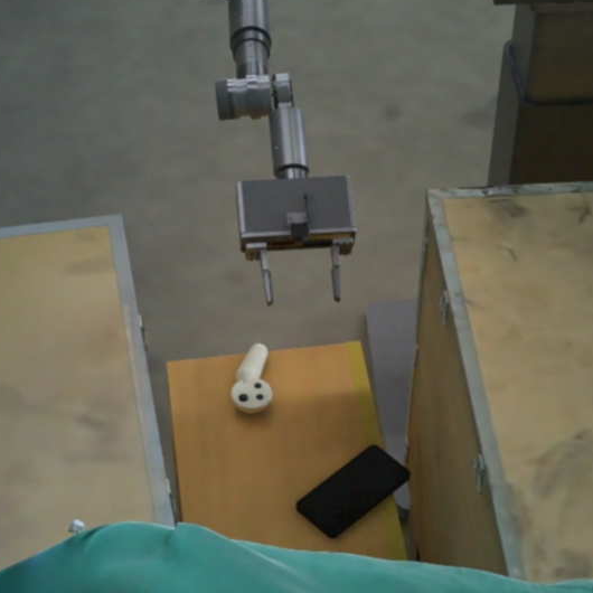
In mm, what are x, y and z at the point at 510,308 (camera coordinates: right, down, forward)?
(268, 15, 2098)

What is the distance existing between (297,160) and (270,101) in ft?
0.329

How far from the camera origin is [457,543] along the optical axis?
2173 millimetres

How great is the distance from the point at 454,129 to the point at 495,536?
67.32 inches

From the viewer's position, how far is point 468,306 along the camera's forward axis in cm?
210.0

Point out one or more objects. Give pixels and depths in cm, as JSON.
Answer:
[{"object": "black phone", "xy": [370, 481], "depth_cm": 238.2}]

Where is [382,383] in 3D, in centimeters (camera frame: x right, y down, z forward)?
(15.0, 15.2, 294.0)

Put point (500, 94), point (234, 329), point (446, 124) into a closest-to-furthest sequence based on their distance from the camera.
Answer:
point (500, 94)
point (234, 329)
point (446, 124)

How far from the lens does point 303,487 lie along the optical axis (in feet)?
7.828

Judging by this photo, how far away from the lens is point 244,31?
2371 millimetres

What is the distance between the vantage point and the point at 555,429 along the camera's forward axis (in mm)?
1959

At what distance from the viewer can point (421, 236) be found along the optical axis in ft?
10.683

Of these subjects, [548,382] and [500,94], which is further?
[500,94]

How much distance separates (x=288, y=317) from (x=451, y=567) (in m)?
1.535

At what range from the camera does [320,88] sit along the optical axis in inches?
140.82

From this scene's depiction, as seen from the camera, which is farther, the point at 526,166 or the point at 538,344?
the point at 526,166

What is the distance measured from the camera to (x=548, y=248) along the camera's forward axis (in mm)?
2175

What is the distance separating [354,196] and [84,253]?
1250 mm
